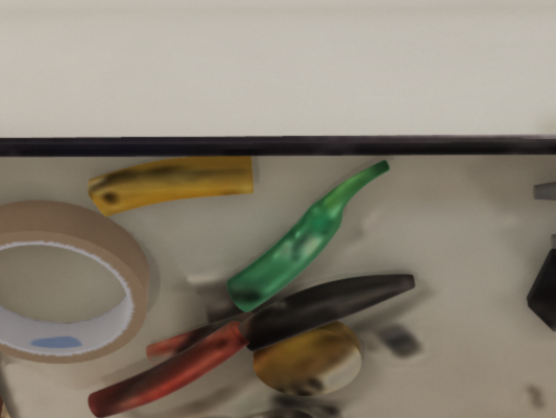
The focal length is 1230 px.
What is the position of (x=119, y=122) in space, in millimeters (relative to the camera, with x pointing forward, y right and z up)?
(455, -58, 32)

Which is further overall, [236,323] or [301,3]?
[236,323]

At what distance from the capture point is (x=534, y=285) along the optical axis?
1.829ft

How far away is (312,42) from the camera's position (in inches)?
17.71

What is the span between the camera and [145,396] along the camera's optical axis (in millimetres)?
581

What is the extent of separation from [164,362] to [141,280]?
6.0cm

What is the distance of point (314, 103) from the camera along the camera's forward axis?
45.5 cm

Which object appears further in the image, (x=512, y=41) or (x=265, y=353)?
(x=265, y=353)

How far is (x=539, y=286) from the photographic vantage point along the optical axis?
0.554m

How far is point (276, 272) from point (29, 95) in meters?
0.138

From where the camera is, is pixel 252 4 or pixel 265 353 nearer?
pixel 252 4

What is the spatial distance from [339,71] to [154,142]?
73 mm

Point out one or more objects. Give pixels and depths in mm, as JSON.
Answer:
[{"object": "tan tape roll", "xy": [25, 224], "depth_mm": 513}, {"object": "green curved handle", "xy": [261, 273], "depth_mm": 534}]

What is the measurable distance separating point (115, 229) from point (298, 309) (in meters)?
0.090

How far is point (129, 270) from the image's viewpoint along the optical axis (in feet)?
1.727

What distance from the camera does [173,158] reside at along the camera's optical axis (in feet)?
1.653

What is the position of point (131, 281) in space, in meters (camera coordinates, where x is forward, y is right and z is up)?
(0.531, -0.063, -0.031)

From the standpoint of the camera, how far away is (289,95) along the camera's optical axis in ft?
1.490
